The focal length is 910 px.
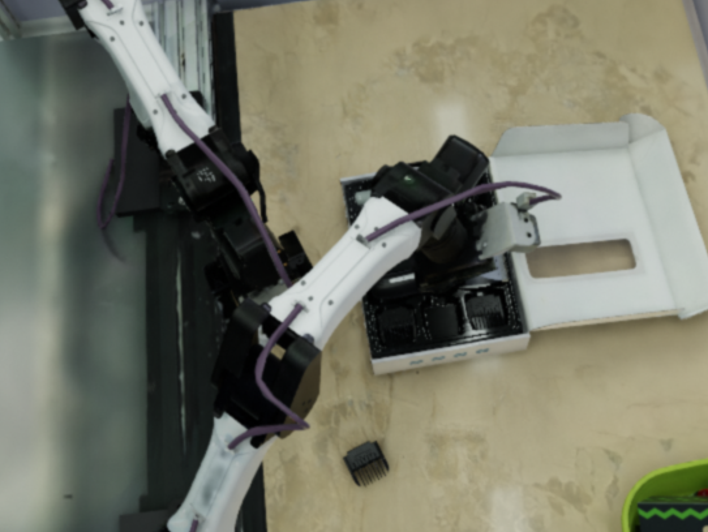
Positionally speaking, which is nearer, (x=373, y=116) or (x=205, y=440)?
(x=205, y=440)

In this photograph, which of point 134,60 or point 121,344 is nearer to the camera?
point 134,60

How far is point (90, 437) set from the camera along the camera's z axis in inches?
48.49

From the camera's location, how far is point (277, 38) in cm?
145.8

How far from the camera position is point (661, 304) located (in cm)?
121.5

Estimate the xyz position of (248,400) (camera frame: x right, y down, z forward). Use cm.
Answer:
(-10.3, 13.2, 89.3)

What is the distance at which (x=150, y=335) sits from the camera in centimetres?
127.9

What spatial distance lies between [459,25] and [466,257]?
504 millimetres

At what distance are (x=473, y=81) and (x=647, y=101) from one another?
25.9 centimetres

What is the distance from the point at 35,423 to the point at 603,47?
0.994 m

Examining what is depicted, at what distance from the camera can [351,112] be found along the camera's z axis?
4.578 feet

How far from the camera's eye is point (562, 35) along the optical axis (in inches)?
55.71

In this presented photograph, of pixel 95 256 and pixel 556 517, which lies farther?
pixel 95 256

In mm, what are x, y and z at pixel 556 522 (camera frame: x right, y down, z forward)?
(255, 323, 1146)

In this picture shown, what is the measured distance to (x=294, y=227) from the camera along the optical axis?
1.331 m

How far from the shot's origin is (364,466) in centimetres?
117.9

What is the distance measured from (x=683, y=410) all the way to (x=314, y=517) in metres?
0.499
